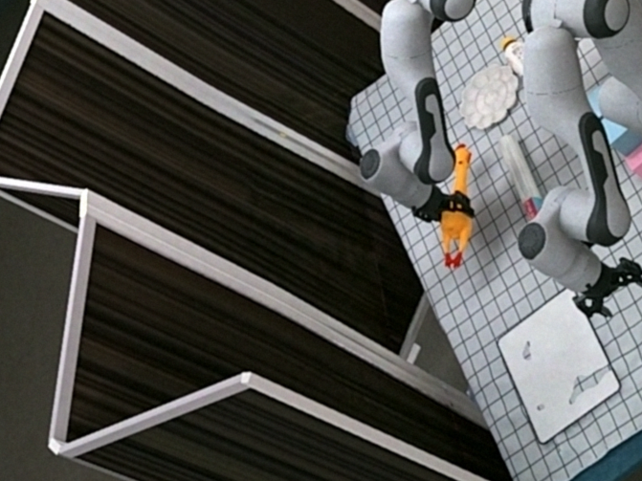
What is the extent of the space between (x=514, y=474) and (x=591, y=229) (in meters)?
0.766

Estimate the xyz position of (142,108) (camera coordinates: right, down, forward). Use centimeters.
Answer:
(-43.7, -32.2, 405.1)

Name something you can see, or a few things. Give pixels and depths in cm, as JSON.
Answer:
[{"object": "plastic food wrap roll", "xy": [513, 163], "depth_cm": 396.3}, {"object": "rubber chicken", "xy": [456, 222], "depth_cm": 394.3}, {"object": "white paint palette", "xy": [496, 96], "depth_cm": 414.7}, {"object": "white board", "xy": [553, 340], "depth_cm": 374.0}]

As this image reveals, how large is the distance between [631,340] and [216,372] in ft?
2.924

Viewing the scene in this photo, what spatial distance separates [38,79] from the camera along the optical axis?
3850 millimetres

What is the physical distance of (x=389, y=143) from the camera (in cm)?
375.4

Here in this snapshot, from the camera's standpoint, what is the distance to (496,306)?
389.5 cm

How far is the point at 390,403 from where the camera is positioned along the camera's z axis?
3.975 m

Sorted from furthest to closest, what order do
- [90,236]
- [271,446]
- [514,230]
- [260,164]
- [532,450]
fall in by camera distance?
[260,164]
[514,230]
[532,450]
[90,236]
[271,446]

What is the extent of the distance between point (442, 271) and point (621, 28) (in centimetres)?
109.7

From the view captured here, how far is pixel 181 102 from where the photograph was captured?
412.4 cm

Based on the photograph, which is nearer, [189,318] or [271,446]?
[271,446]

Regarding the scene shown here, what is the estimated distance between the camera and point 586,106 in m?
3.122

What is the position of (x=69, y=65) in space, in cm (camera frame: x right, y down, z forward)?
(-59.2, -41.2, 389.4)

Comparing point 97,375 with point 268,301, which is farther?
point 268,301

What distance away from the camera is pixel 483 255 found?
3.979m

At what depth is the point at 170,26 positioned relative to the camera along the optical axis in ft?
13.568

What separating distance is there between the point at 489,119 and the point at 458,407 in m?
0.724
